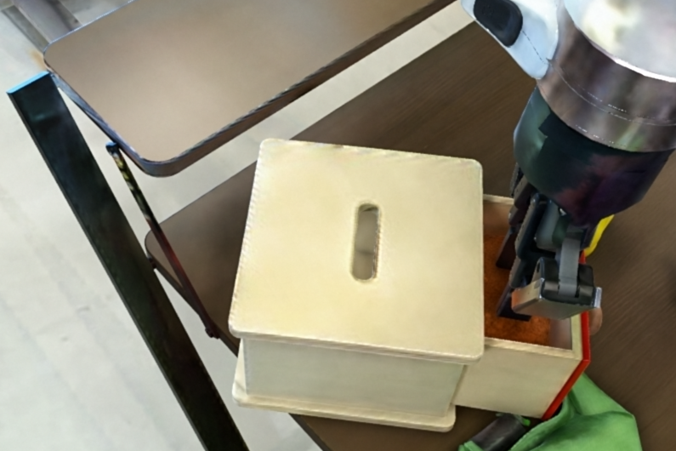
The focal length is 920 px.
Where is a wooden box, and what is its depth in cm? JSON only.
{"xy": [360, 240], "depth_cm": 67.8}
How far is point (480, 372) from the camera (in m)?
0.573
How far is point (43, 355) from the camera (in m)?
1.423
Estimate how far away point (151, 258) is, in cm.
70.2
